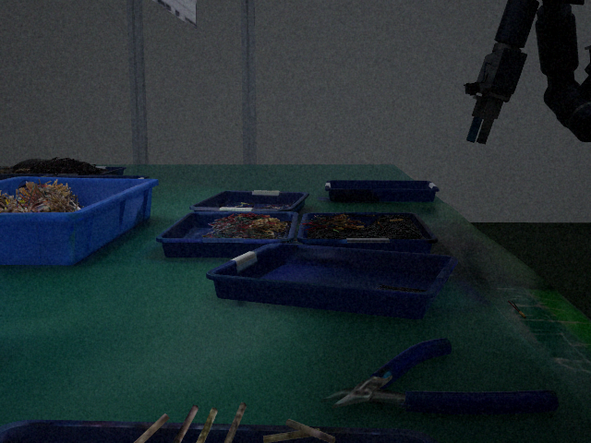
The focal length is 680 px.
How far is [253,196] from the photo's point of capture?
125.9cm

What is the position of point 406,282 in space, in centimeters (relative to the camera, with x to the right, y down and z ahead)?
(11.3, 6.3, 69.5)

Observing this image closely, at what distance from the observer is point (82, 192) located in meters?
1.125

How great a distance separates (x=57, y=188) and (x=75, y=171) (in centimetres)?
57.2

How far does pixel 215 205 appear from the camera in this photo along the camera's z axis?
3.874 ft

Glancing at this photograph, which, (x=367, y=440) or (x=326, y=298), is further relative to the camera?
(x=326, y=298)

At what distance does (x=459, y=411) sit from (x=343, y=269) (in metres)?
0.361

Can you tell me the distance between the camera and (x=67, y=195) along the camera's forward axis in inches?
42.96

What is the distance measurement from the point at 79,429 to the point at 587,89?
50.08 inches

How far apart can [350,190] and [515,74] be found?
1.188 ft

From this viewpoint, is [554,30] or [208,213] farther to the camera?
[554,30]

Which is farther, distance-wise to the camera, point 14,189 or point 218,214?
point 14,189

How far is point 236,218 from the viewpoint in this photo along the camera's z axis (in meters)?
0.941

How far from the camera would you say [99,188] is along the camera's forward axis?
1123mm

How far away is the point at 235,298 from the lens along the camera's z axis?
2.103 ft

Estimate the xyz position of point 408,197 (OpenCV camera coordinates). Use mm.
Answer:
(216, -45, 1302)

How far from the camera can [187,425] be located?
33.2 cm
